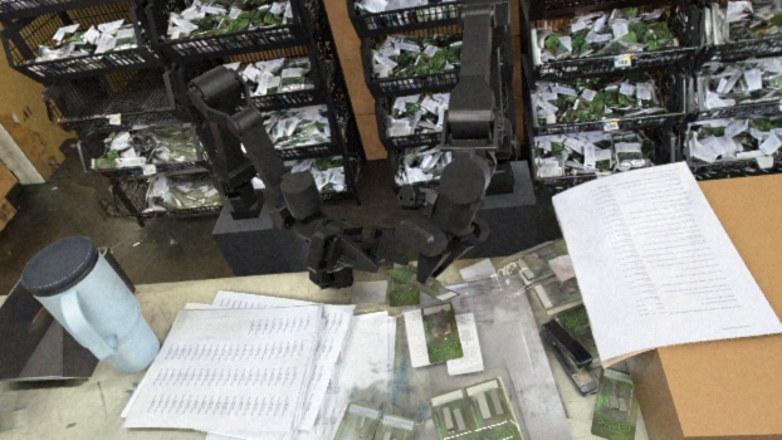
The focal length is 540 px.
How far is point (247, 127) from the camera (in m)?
0.889
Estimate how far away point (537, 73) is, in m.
2.030
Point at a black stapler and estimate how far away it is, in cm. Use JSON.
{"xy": [580, 377], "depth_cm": 79.0}
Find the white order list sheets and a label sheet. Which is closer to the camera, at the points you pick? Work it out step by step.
White order list sheets: at (680, 282), depth ≈ 70.3 cm
Label sheet: at (307, 415), depth ≈ 81.4 cm
Comparison: 70.3 < 81.4
Answer: white order list sheets
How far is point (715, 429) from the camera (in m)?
0.569
